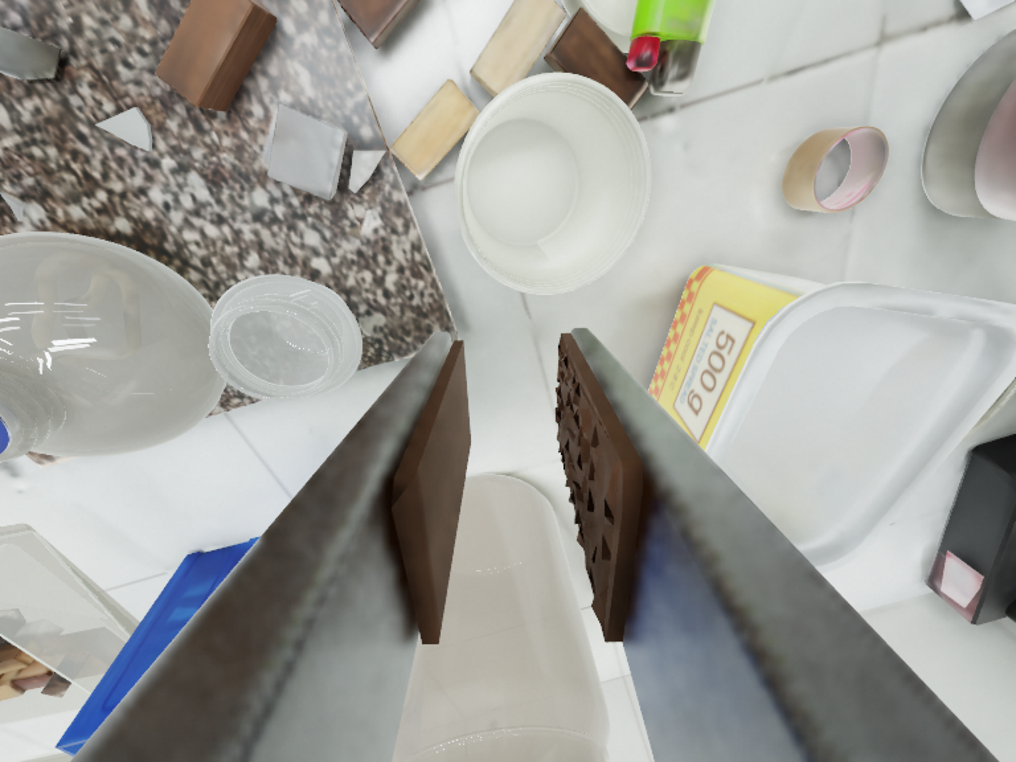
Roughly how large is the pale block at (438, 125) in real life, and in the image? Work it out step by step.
Physical span ≈ 3.0 cm
Opposite edges: (404, 163), (465, 96)
Span in pixels = √((465 − 404)² + (163 − 96)²) = 91 px
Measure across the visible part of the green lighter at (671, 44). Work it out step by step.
Physical span ≈ 2.3 cm
Opposite edges: (629, 37), (701, 50)
Span in pixels = √((701 − 629)² + (50 − 37)²) = 73 px
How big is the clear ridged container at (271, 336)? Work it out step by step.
Physical span ≈ 4.4 cm
Opposite edges: (279, 402), (292, 276)
Span in pixels = √((292 − 279)² + (402 − 276)²) = 127 px
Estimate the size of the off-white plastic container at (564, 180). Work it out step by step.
Physical span ≈ 5.5 cm
Opposite edges: (454, 183), (650, 183)
Span in pixels = 650 − 454 = 196 px
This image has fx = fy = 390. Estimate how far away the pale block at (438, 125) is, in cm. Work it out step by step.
Distance from the camera = focal length × physical span / span in pixels = 390 × 3.0 / 91 = 12.9 cm
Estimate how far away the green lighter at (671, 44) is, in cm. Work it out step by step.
Distance from the camera = focal length × physical span / span in pixels = 390 × 2.3 / 73 = 12.3 cm
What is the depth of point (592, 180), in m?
0.149
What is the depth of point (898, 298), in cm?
11.2
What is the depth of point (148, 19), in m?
0.117
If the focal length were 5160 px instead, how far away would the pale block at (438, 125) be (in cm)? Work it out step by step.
Distance from the camera = focal length × physical span / span in pixels = 5160 × 3.0 / 91 = 170.1 cm
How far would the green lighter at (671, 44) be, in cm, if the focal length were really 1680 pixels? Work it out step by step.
Distance from the camera = focal length × physical span / span in pixels = 1680 × 2.3 / 73 = 52.9 cm
